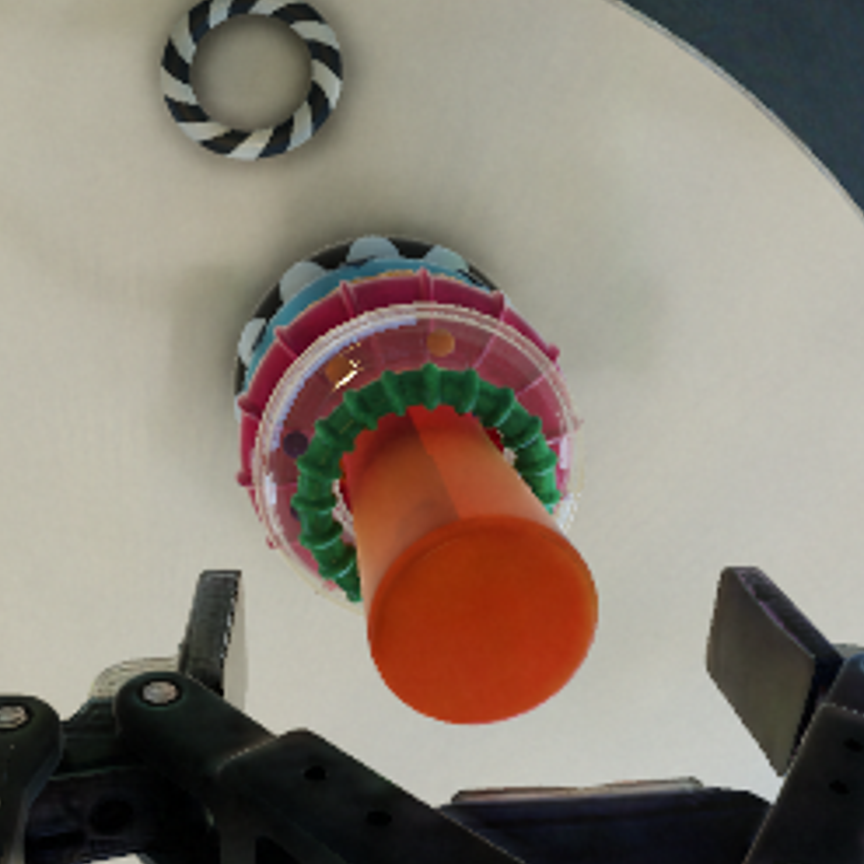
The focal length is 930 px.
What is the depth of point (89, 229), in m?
0.305
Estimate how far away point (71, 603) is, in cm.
36.5
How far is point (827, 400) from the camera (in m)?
0.341
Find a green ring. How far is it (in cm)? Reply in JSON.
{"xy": [501, 404], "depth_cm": 20.2}
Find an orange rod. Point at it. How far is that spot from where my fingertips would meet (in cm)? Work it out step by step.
Where the fingertips would meet: at (478, 586), depth ~ 17.3 cm
Orange rod: at (519, 627), depth ~ 15.6 cm
Ahead = object depth - fingertip depth = 15.6 - 17.3 = -1.7 cm
Right of the fingertips ~ 0.5 cm
Down from the fingertips ~ 0.7 cm
Total distance = sqrt(ahead**2 + right**2 + down**2) = sqrt((-1.7)**2 + 0.5**2 + 0.7**2) = 1.9 cm
